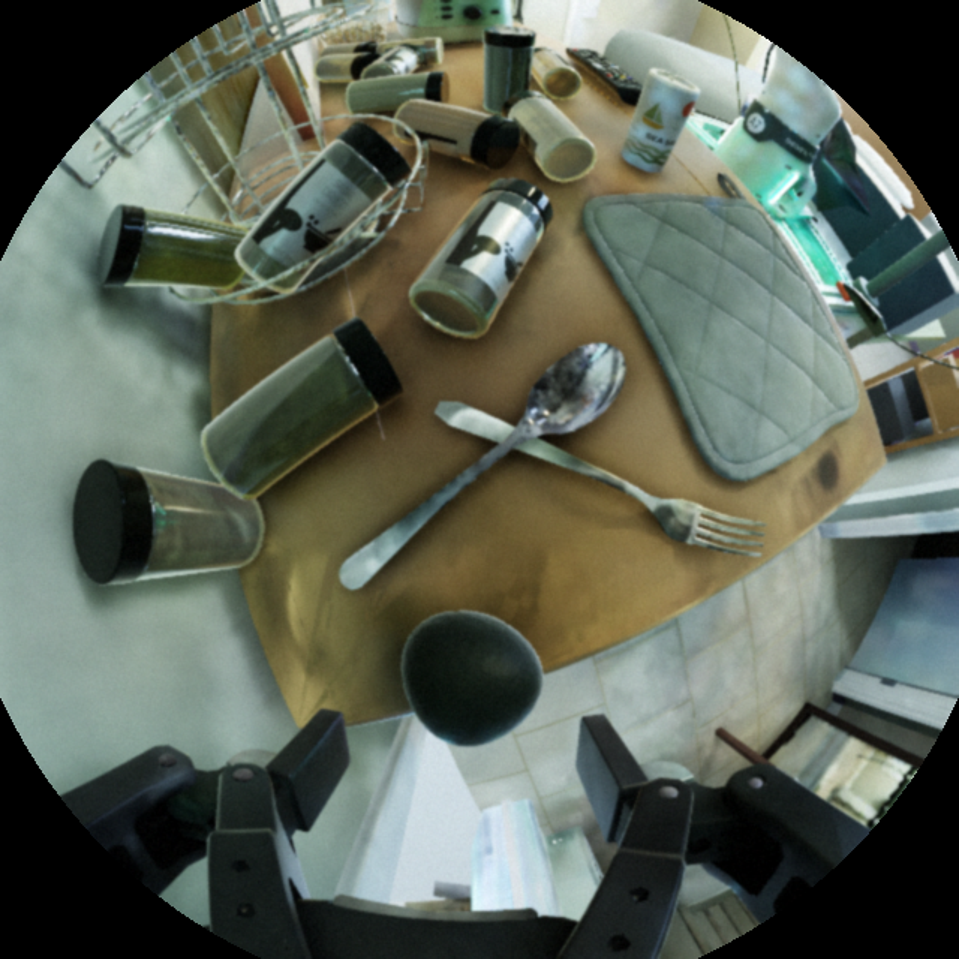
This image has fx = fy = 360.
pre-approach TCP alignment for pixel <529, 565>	0.03 m right; 0.05 m up.
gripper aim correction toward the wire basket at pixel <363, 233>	0.06 m left; 0.23 m up.
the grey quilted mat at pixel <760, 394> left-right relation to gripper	Right.
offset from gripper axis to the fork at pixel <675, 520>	0.11 m right; 0.07 m up.
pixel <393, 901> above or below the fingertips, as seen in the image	Below.
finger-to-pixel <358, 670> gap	0.08 m.
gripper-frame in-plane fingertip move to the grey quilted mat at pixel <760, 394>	0.18 m right; 0.14 m up.
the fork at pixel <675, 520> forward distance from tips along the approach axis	0.06 m.
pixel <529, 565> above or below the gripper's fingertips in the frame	Above.
